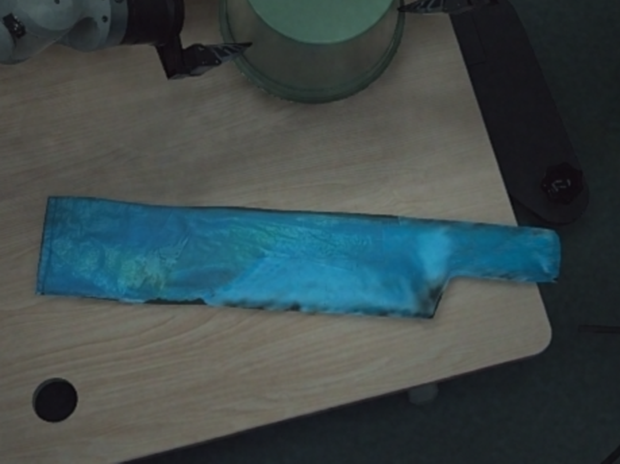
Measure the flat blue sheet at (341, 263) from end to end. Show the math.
Actual span ≈ 58.2 cm
Edges: (40, 246), (557, 276)
Span in pixels = √((557 - 40)² + (276 - 246)²) = 518 px
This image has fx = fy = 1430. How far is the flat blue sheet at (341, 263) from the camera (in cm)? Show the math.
Distance from the camera = focal length · actual span / span in pixels = 1430 · 58.2 / 518 = 160.7 cm
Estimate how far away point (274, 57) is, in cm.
154.6
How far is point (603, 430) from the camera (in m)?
2.159
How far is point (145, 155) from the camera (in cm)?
166.0
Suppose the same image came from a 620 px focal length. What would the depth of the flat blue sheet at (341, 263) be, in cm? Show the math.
Distance from the camera = focal length · actual span / span in pixels = 620 · 58.2 / 518 = 69.7 cm
